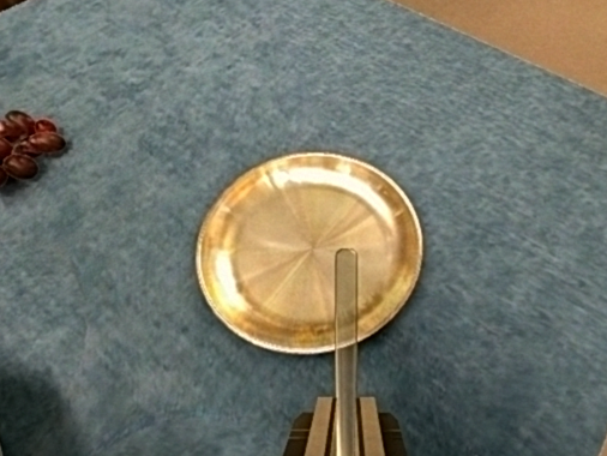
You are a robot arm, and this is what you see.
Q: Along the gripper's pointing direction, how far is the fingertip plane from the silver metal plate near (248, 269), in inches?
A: 4.3 in more.
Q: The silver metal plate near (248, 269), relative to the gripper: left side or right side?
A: Going by the photo, left.
